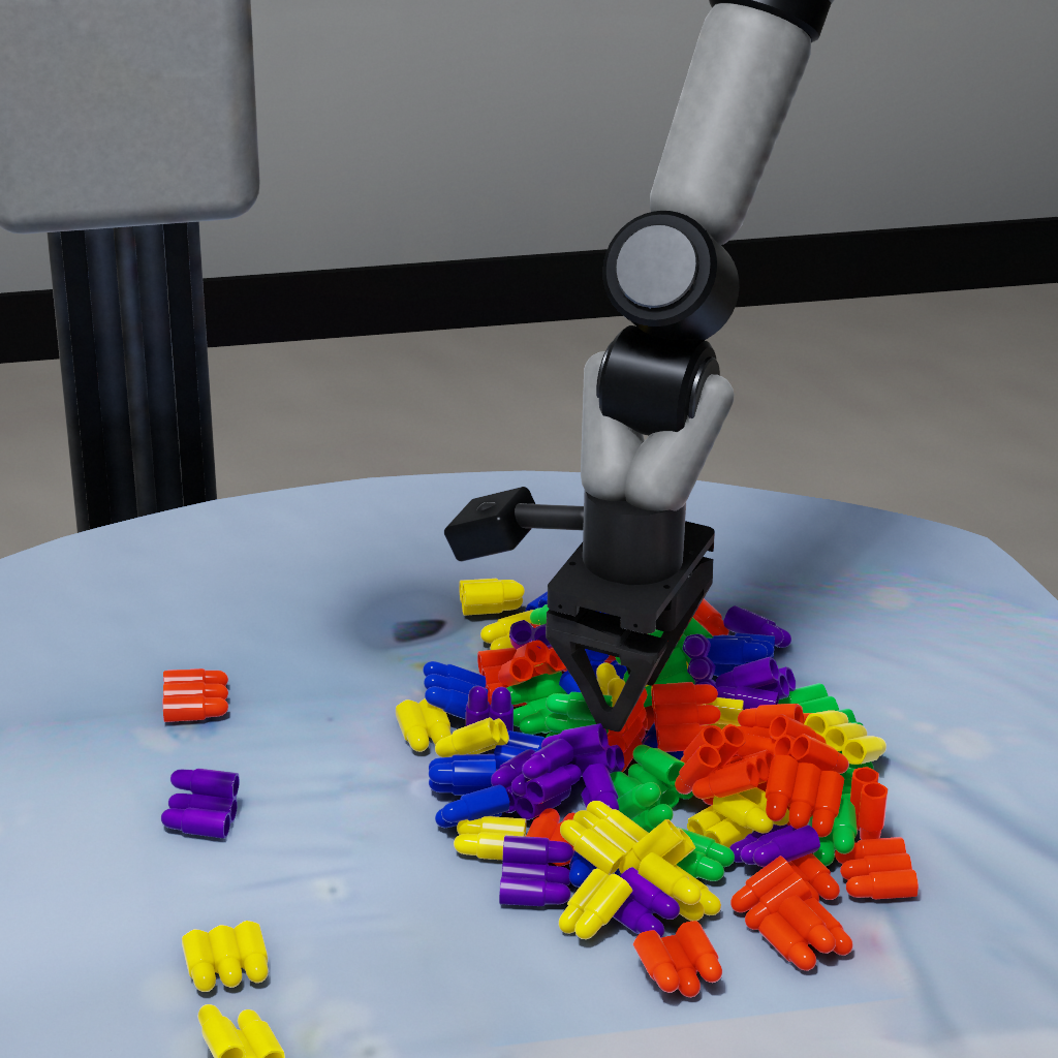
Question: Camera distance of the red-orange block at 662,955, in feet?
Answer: 4.5 feet

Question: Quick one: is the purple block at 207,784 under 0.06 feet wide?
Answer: no

